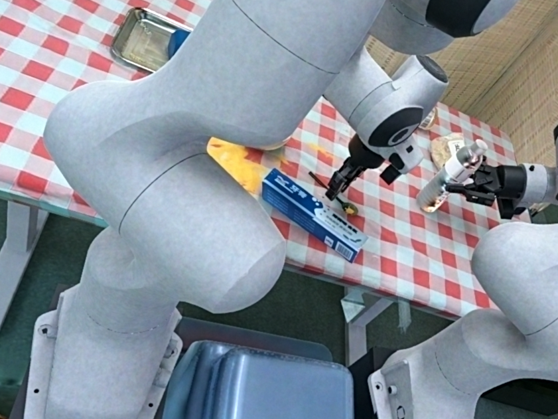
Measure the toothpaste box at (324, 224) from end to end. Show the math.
Actual span ~ 22.3 cm
Edges: (263, 179), (359, 250)
Apparent span = sqrt((359 - 263)**2 + (250 - 179)**2) = 119 px
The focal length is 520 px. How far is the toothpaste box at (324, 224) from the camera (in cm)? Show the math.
Distance = focal length * actual span / apparent span = 520 * 22.3 / 119 = 97.4 cm
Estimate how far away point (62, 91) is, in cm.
91.2
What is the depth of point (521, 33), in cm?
164.2
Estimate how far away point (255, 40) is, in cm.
36.7
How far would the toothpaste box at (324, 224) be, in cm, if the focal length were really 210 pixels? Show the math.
Distance = focal length * actual span / apparent span = 210 * 22.3 / 119 = 39.4 cm
